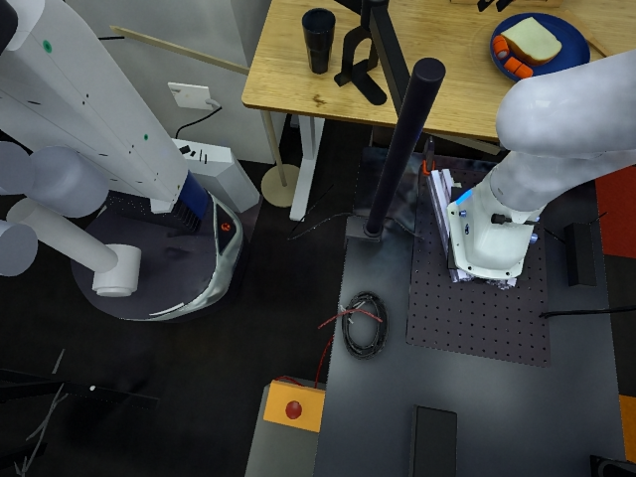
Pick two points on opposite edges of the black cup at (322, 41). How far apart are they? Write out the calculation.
Physical size ≈ 6.4 cm
Edges: (305, 41), (332, 41)
Size in pixels = 332 - 305 = 27 px
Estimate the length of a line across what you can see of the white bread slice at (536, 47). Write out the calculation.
Physical size ≈ 13.2 cm
Edges: (514, 25), (549, 60)
Size in pixels = √((549 - 514)² + (60 - 25)²) = 49 px
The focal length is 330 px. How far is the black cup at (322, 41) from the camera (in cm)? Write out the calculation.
Distance from the camera = focal length · physical size / size in pixels = 330 · 6.4 / 27 = 78.2 cm
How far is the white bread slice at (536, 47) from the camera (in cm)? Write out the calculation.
Distance from the camera = focal length · physical size / size in pixels = 330 · 13.2 / 49 = 88.9 cm
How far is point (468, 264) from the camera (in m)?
0.725
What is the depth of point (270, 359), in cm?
142.3
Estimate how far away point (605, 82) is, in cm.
36.3
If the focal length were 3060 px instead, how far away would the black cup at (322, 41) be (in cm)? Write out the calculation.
Distance from the camera = focal length · physical size / size in pixels = 3060 · 6.4 / 27 = 725.3 cm
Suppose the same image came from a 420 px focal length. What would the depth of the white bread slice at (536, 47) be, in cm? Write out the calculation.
Distance from the camera = focal length · physical size / size in pixels = 420 · 13.2 / 49 = 113.1 cm
